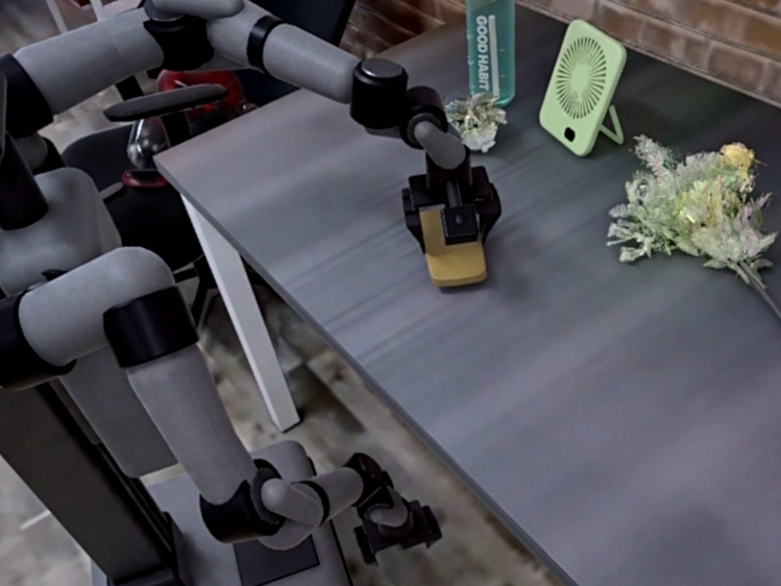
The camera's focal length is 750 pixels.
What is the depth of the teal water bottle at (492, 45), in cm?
120.7
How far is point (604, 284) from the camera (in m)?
0.99
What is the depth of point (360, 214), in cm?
115.7
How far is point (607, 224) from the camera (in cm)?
106.4
